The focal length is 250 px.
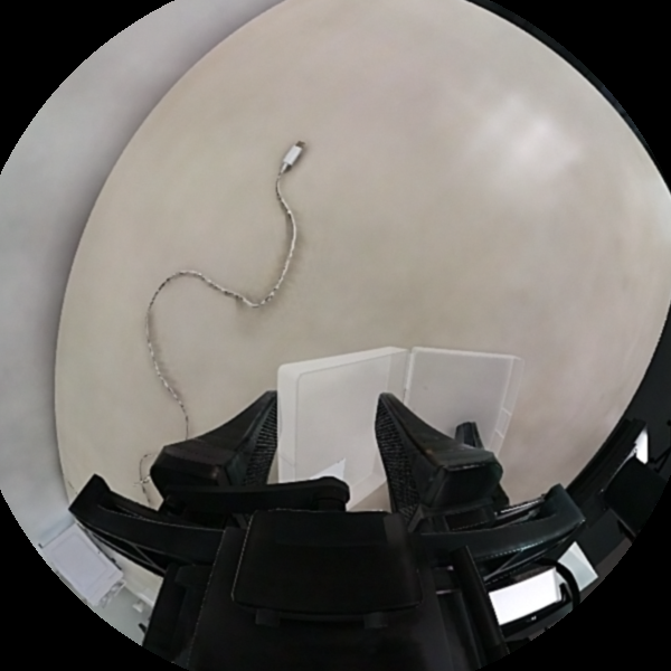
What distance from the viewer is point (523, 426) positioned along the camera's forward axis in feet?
0.563

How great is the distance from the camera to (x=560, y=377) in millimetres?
161

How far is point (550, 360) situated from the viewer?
0.161 metres

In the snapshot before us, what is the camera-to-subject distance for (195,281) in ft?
0.629

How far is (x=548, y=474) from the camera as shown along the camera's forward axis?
0.173 m

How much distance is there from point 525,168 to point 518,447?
24.8cm

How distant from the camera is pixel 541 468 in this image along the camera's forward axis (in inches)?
6.83

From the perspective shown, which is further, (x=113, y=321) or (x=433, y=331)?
(x=113, y=321)

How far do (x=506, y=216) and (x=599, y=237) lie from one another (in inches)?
4.87

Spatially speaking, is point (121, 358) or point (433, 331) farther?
point (121, 358)

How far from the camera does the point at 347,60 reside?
0.141 metres

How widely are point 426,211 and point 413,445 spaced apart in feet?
0.517

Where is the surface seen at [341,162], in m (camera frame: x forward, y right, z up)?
(0.162, 0.005, 0.132)

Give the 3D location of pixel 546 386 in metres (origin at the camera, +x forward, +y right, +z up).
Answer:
(0.164, 0.183, -0.045)

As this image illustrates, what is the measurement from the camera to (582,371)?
0.512ft

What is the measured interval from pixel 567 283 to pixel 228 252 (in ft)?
0.944

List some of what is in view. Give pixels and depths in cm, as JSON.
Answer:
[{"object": "earphone cable", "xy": [298, 148], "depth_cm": 15.9}]

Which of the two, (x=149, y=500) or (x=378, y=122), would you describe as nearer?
(x=378, y=122)
